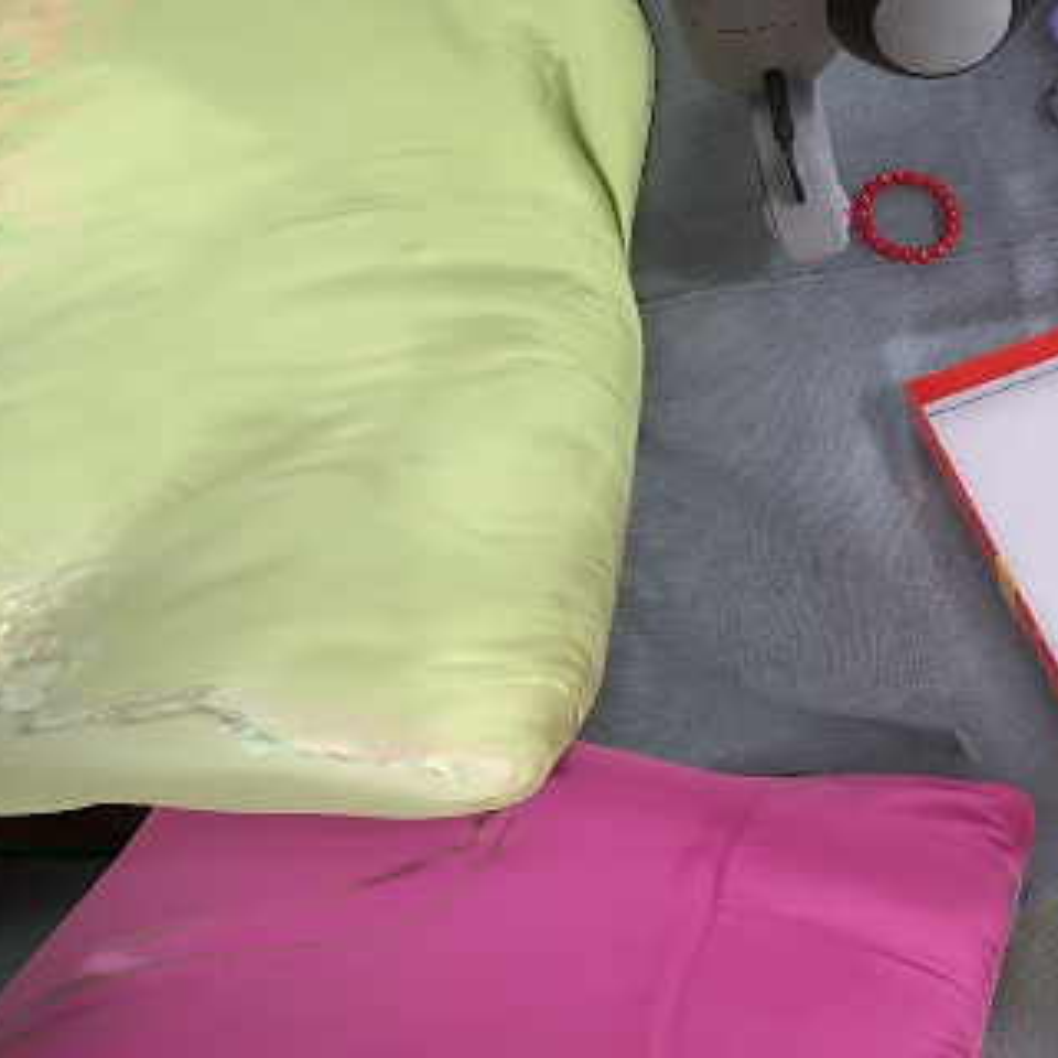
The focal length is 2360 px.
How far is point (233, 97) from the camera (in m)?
1.349
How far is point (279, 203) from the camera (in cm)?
128.1
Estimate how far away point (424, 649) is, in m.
0.974
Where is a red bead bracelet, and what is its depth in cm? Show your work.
Pixel: (940, 190)
Opposite edges: (856, 207), (962, 228)
Span in the image = √((962 − 856)² + (228 − 207)²) = 108 px
Real span ≈ 6.1 cm
Distance from the camera = focal length × real span ÷ span in the image = 2360 × 6.1 ÷ 108 = 133.3 cm
